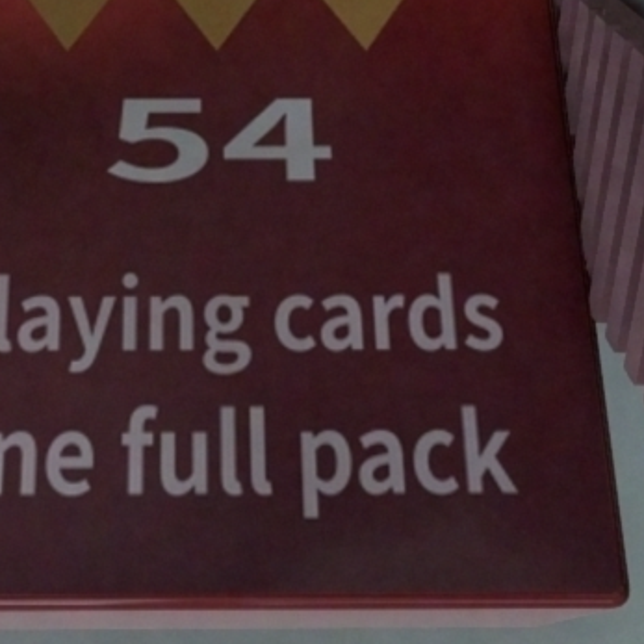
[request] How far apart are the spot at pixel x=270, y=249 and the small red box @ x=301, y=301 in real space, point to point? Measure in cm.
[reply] 0.4 cm.
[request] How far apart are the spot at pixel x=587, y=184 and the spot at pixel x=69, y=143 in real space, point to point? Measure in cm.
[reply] 3.8 cm.
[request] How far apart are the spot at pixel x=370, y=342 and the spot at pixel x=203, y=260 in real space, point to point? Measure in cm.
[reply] 1.3 cm.
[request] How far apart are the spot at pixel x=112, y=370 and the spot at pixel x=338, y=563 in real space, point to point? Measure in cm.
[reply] 2.0 cm.
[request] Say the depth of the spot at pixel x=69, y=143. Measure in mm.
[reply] 89 mm.
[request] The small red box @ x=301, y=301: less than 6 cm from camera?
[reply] No.
